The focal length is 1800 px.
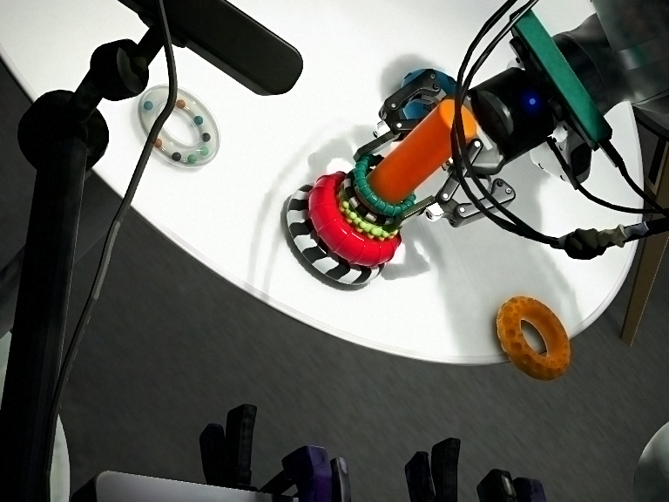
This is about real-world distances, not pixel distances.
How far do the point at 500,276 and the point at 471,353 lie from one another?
12.0 cm

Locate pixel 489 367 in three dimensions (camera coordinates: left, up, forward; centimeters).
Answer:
(-29.5, -22.2, 344.0)

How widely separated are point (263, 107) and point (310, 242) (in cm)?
16.5

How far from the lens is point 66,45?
1561mm

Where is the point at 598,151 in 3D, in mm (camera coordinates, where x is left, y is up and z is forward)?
(-293, 111, 2005)

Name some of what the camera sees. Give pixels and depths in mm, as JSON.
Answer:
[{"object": "green toy", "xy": [359, 166], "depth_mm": 1576}, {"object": "dimpled ring", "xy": [530, 308], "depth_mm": 1739}, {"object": "red ring", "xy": [332, 219], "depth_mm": 1575}, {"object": "clear ring", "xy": [209, 152], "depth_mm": 1568}, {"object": "small striped ring", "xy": [364, 210], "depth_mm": 1572}]

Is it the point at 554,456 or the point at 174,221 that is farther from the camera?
the point at 554,456

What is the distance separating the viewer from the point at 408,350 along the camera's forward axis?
162.7cm

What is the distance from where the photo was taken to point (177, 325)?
2995mm

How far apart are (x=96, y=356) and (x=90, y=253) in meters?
0.199

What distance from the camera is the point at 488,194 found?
1.309m

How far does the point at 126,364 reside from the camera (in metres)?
2.881

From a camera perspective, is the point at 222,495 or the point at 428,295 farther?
the point at 428,295

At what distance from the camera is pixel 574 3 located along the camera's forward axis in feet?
7.048

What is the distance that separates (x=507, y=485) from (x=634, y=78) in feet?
1.220

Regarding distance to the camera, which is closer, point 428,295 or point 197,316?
point 428,295

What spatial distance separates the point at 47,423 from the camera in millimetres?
853

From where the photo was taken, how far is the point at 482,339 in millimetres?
1701
